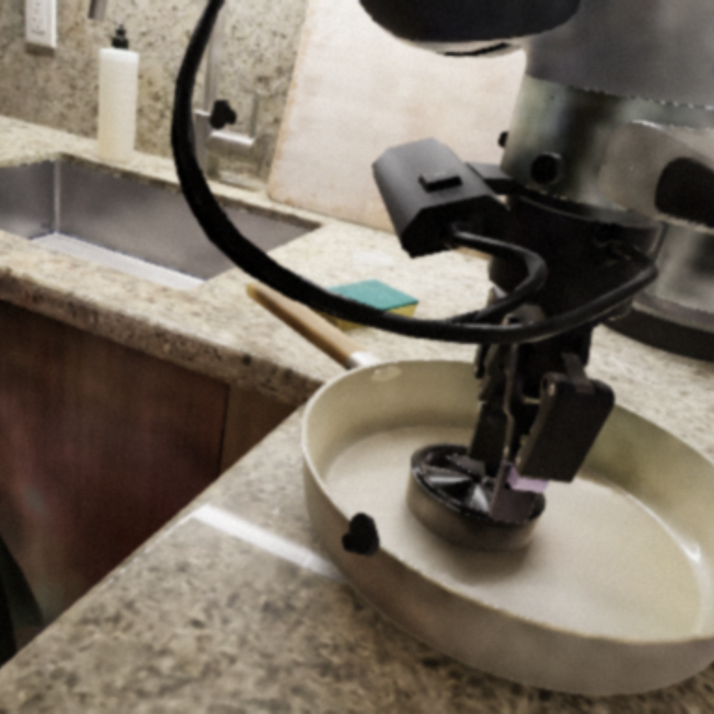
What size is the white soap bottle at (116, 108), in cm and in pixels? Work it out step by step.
Real span ≈ 17.9 cm
Endpoints: (114, 161), (119, 48)
Apparent span = √((119 − 114)² + (161 − 48)²) = 113 px
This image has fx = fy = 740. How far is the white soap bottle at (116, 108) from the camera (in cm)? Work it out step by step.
Distance from the camera = focal length × real span / apparent span = 740 × 17.9 / 113 = 117.2 cm
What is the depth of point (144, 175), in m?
1.233
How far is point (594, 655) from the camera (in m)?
0.342
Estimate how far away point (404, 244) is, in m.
0.302
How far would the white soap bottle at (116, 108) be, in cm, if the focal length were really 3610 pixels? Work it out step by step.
Distance from the camera = focal length × real span / apparent span = 3610 × 17.9 / 113 = 571.8 cm
